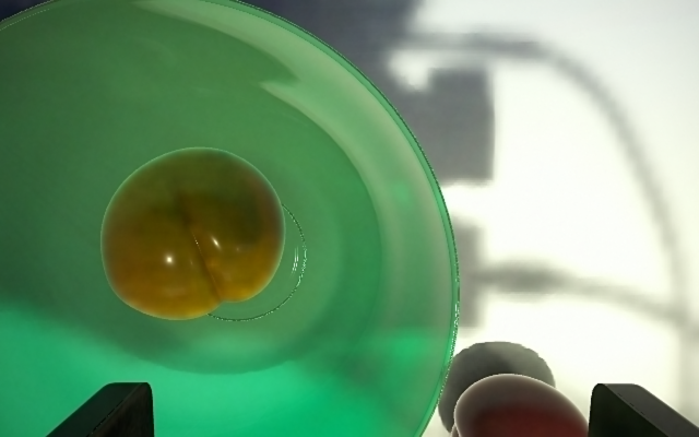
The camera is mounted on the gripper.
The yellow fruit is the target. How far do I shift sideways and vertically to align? 4.6 cm to the left, then 2.0 cm up
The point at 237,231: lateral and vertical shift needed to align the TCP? 3.8 cm to the left, then 2.4 cm up
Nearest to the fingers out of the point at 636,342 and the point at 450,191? the point at 450,191
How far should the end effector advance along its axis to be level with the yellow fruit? 5.4 cm
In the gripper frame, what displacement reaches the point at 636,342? 12.2 cm to the right, then 3.4 cm down, then 11.6 cm forward
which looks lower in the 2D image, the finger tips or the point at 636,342 the finger tips
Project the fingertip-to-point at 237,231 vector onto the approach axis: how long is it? 5.7 cm
